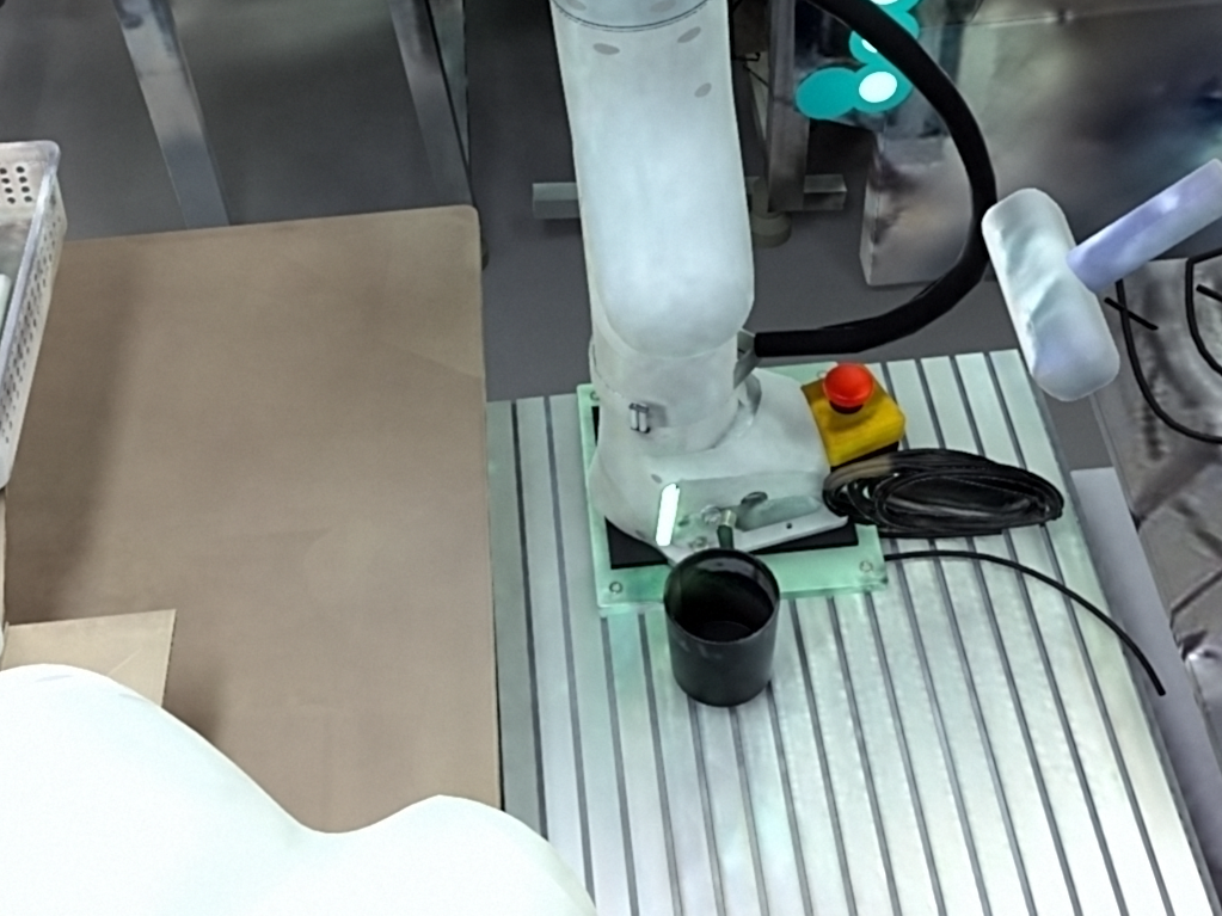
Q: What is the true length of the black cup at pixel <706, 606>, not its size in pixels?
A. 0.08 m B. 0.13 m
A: B. 0.13 m
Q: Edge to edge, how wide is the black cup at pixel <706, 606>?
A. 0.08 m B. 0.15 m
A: A. 0.08 m
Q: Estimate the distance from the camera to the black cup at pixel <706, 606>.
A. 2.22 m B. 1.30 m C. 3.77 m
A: B. 1.30 m
